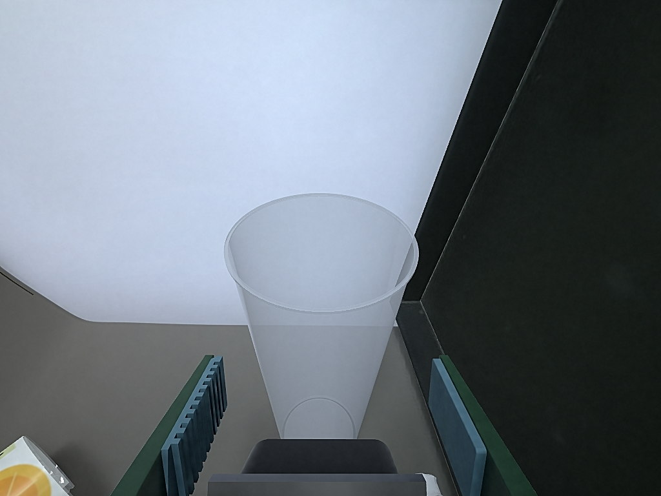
Along the direction of approach, how far does the plain frosted plastic cup at column 297, row 296 lie ahead of the tips?
A. 685mm
B. 324mm
C. 153mm
D. 73mm
=> D. 73mm
What's the spacing between the jaw tips and pixel column 489, row 252?
A. 70mm
B. 324mm
C. 32mm
D. 150mm
=> D. 150mm
How much further along its pointing direction must the tool tip go to reach the level of pixel column 610, row 36?
A. 30mm
B. 17mm
C. 53mm
=> C. 53mm
Which vertical way does the arm shift, in its camera's picture, to aim straight at pixel column 610, row 36?
A. down
B. up
=> B. up
The plain frosted plastic cup at column 297, row 296 sideways from the fingers: how far in millimeters?
=> 19mm to the left
Camera view: pixel column 610, row 36 left or right of the gripper?
A. left
B. right
=> B. right
How much should the claw move across and up or down to aim at pixel column 512, row 305?
A. 112mm to the left; 0mm up
B. 112mm to the right; 0mm up
=> B. 112mm to the right; 0mm up
